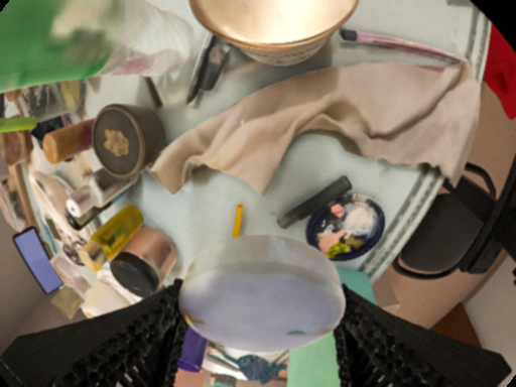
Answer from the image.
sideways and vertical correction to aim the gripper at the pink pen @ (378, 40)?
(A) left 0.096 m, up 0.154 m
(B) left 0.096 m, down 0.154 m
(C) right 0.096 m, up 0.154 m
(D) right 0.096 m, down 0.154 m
C
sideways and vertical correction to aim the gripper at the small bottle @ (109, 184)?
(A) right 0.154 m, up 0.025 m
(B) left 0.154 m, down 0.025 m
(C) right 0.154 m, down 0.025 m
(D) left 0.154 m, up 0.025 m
D
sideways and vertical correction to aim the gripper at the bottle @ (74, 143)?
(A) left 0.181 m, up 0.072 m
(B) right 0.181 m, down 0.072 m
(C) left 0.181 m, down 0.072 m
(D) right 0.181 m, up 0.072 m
A
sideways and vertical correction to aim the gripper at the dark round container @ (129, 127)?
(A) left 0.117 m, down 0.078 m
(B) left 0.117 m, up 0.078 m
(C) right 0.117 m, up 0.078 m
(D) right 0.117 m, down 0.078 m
B
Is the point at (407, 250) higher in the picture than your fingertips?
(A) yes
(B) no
A
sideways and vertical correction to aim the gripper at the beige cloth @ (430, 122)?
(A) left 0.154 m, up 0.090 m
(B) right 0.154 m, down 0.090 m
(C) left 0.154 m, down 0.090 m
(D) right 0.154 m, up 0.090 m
D
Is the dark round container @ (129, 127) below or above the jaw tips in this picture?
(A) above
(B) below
A
